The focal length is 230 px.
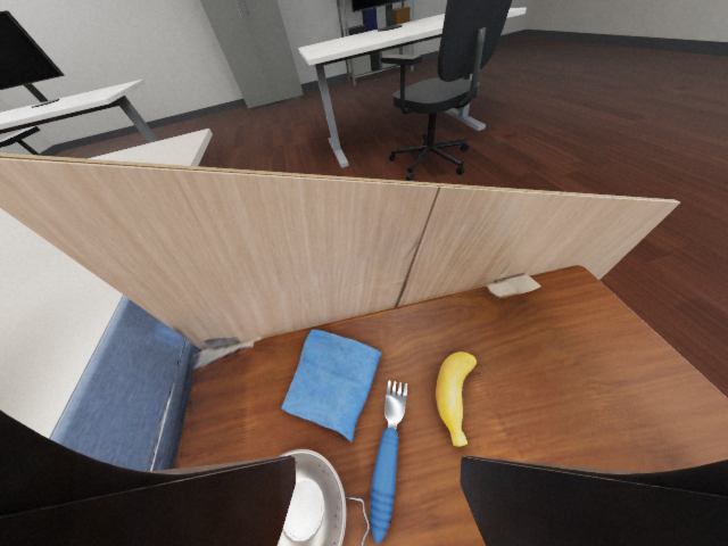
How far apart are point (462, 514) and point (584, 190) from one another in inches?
73.61

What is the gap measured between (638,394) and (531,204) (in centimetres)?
24.6

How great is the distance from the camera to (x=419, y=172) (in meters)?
1.811

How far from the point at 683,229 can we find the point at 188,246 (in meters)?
1.963

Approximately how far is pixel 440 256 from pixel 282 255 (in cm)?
19.9

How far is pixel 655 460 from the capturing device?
0.228 metres

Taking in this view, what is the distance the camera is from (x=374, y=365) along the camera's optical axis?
315mm

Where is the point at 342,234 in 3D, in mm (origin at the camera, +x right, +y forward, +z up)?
(-23, 252, 41)

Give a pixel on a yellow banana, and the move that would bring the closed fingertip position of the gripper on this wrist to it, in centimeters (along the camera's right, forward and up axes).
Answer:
(455, 378), offset (10.3, 18.6, -5.1)

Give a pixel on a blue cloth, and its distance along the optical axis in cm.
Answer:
(329, 395), 30.0 cm

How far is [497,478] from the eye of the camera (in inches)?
2.50

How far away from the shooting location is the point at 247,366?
34.9 centimetres

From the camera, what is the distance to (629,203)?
0.974 ft

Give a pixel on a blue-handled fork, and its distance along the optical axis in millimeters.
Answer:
(379, 515), 222 millimeters

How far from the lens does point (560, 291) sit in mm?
354

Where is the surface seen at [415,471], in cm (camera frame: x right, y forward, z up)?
(5.5, 24.8, -21.2)

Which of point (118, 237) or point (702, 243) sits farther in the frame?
point (702, 243)

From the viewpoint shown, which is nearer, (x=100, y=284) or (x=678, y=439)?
(x=678, y=439)

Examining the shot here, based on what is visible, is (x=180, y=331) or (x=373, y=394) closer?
(x=373, y=394)

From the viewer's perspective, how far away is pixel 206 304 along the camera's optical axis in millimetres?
296
